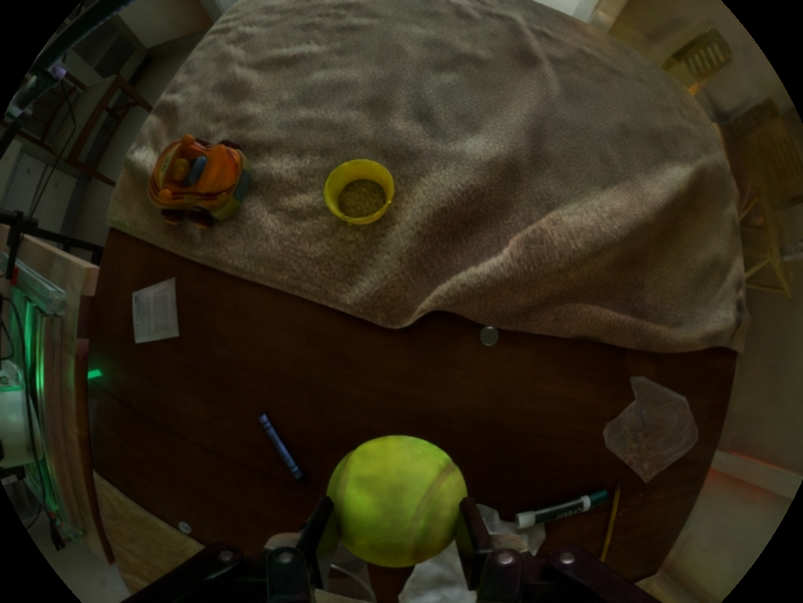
the yellow hollow cylinder seen at (365, 170) L-R distance from jaws:
0.032 metres left
the small white printed packet seen at (156, 298) L-R distance from jaws:
0.279 metres left
the green marker seen at (529, 520) L-R distance from jaws:
0.140 metres right
the clear plastic bag seen at (649, 436) L-R distance from jaws:
0.281 metres right
end effector approach distance the yellow hollow cylinder seen at (365, 170):
0.137 metres
gripper advance to level with the clear plastic bag seen at (649, 436):
0.129 metres
remaining gripper advance to the green marker seen at (529, 520):
0.145 metres
viewer distance to the small white printed packet seen at (156, 298):
0.267 metres
